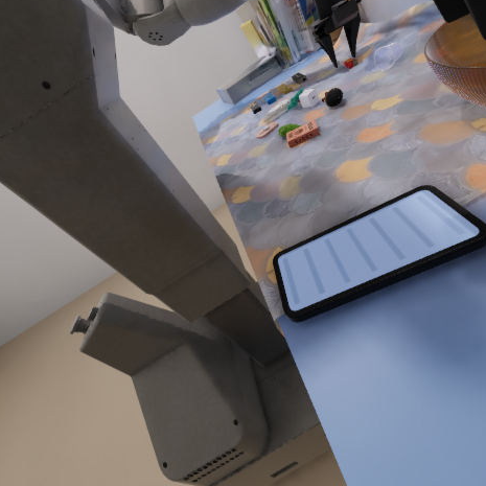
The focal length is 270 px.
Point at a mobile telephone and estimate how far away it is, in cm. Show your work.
Location: (317, 262)
Edge pixels: (278, 287), (468, 210)
Span in pixels = √((468 − 278)² + (287 − 210)²) = 205 px
Actual span ≈ 16.6 cm
Depth = focal length × actual span ÷ span in pixels = 270 × 16.6 ÷ 205 = 21.9 cm
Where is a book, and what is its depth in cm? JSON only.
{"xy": [301, 28], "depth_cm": 85.3}
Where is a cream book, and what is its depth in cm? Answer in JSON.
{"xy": [264, 39], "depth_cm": 91.2}
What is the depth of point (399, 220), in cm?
23.2
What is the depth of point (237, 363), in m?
0.70
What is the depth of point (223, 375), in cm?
62.8
